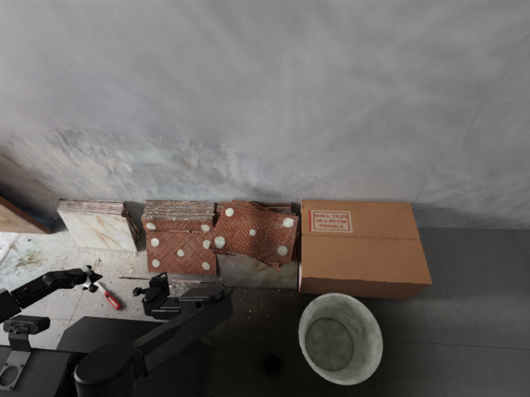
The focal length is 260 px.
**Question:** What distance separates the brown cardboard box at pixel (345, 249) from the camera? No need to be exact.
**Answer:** 1.2 metres

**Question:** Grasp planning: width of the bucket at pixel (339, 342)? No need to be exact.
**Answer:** 0.3 metres

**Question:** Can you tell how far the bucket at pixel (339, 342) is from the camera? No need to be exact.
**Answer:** 1.2 metres

